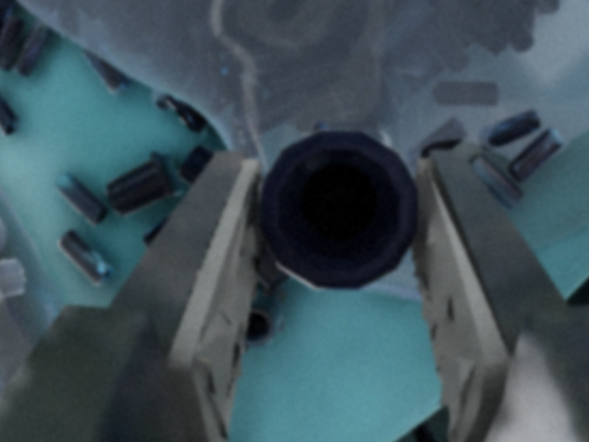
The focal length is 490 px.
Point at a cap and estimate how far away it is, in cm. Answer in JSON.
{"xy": [365, 211], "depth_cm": 8.7}
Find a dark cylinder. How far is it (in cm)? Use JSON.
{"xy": [523, 170], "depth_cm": 22.6}
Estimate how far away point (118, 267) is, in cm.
24.5
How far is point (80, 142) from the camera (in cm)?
24.5
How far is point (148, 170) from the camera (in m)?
0.223
